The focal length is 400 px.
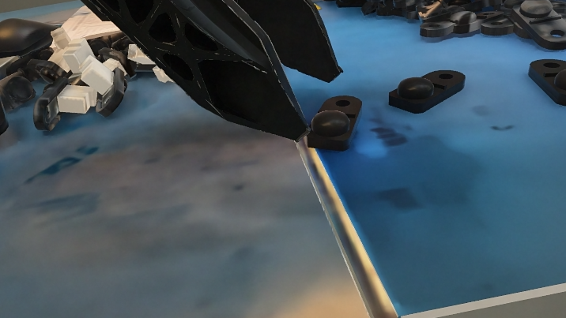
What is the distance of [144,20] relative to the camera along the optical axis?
0.328 ft

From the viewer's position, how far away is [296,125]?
0.115m

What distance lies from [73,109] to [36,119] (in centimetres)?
2.6

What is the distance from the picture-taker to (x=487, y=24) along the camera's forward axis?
26.8 centimetres

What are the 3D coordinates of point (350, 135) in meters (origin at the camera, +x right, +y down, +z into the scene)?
(0.028, -0.010, 0.169)

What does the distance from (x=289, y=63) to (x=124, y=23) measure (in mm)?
82

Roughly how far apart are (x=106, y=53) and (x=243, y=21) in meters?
0.215

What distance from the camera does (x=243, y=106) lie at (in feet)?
0.374

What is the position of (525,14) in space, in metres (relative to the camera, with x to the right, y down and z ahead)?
(0.146, -0.088, 0.247)

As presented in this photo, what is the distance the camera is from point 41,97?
0.213 m

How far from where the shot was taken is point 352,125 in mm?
176

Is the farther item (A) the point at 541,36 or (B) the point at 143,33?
(A) the point at 541,36

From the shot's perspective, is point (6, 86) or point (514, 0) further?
point (514, 0)

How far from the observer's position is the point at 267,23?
165 mm

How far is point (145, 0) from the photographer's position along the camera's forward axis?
0.106 metres

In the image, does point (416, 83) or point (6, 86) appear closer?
point (416, 83)

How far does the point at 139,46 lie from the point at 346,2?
30.5cm

